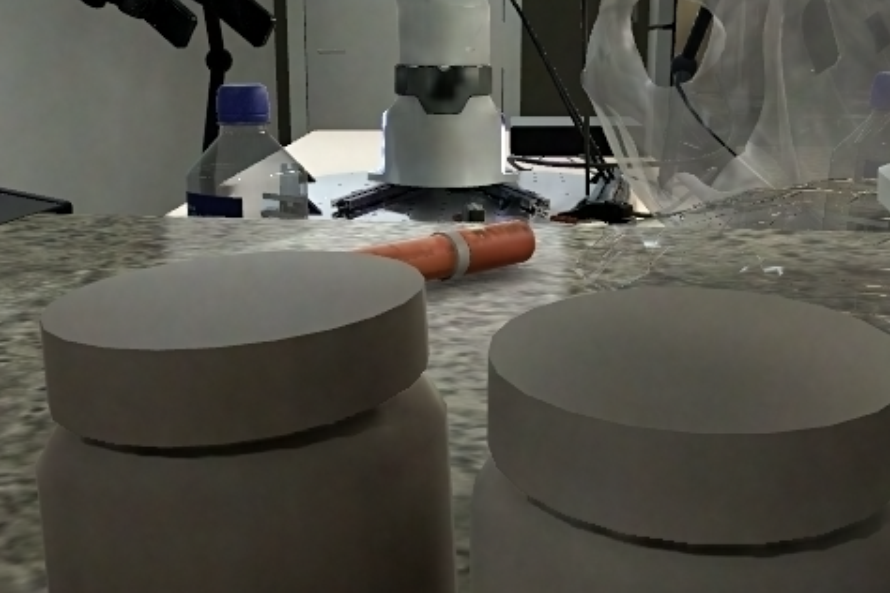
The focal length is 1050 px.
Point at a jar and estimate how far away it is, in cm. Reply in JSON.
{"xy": [231, 528], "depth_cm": 10.7}
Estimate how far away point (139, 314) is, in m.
0.120
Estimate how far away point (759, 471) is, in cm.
8.6
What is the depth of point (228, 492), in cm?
10.8
